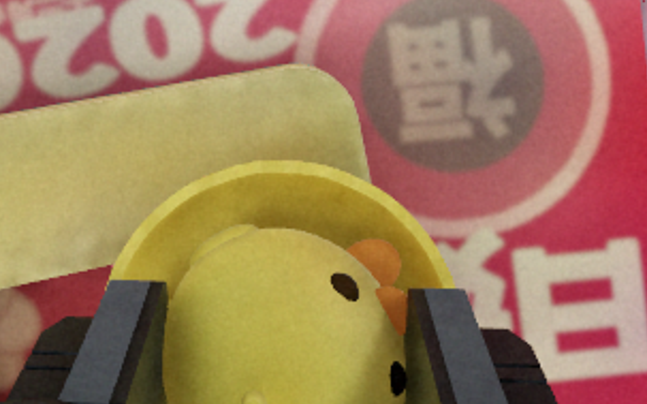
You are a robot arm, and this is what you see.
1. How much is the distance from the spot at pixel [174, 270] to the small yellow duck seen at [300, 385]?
3.9 cm
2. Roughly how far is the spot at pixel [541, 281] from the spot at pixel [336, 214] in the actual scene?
5.0 cm
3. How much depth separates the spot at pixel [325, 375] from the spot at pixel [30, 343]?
6.5 cm
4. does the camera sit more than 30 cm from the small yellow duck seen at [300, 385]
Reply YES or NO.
NO
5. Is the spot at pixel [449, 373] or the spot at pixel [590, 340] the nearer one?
The spot at pixel [449, 373]
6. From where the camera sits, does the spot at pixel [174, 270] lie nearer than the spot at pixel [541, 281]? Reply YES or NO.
YES
